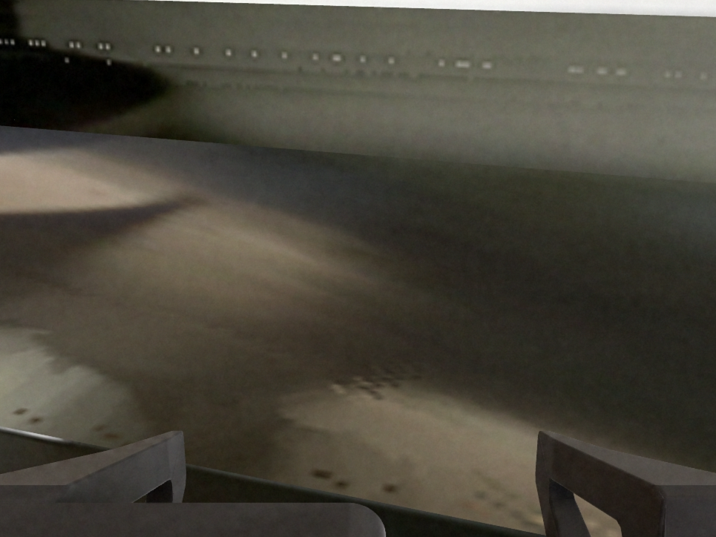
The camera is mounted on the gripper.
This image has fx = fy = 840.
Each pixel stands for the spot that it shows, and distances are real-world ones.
Between the spot at (13,239) and the spot at (369,446), the distance is 29.7 cm.
From the viewpoint of this photo, the spot at (369,446) is 28.2 cm away.
Comparing the spot at (534,174) with the spot at (574,245), the object at greater depth is the spot at (534,174).
Of the spot at (13,239) and the spot at (711,510), the one nearer the lens is the spot at (711,510).
Going straight from the spot at (711,510) to the spot at (534,174) covers 54.1 cm.
The distance between the lens and the spot at (67,245) is 47.8 cm.
The distance separating the spot at (574,245) and the spot at (67,245) is roughly 29.1 cm.
